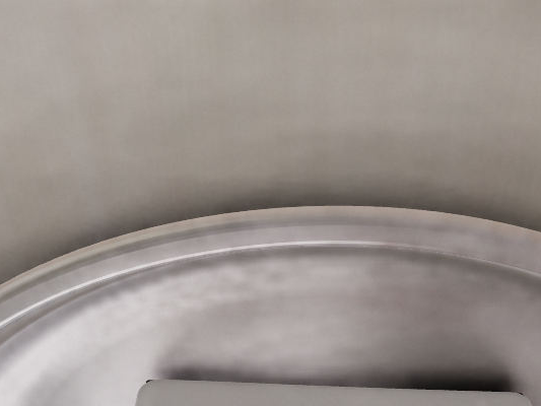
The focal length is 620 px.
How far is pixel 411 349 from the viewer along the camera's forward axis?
129mm

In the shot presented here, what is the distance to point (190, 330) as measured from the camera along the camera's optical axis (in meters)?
0.126

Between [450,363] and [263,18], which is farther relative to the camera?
[450,363]

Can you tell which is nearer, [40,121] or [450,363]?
[40,121]

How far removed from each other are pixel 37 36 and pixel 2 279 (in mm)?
51

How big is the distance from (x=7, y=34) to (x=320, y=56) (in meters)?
0.048

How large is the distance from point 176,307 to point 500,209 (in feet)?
0.208

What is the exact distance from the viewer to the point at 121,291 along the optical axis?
0.117m

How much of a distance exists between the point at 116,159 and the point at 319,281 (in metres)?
0.044

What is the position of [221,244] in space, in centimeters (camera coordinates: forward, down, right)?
(9.3, 0.6, -0.7)

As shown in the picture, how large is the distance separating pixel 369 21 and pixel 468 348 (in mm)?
73

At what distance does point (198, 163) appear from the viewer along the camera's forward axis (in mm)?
105

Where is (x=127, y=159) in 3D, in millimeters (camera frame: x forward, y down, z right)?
(105, -7, -24)

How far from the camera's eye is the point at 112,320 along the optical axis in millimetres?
123

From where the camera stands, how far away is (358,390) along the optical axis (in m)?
0.130

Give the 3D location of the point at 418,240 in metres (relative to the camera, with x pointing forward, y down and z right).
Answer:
(0.093, 0.006, 0.022)

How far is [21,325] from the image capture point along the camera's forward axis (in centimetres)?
11.4

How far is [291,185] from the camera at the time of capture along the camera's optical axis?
0.354ft

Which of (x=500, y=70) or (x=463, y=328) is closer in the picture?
(x=500, y=70)

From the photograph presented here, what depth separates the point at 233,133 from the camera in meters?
0.102

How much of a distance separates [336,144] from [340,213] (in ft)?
0.055
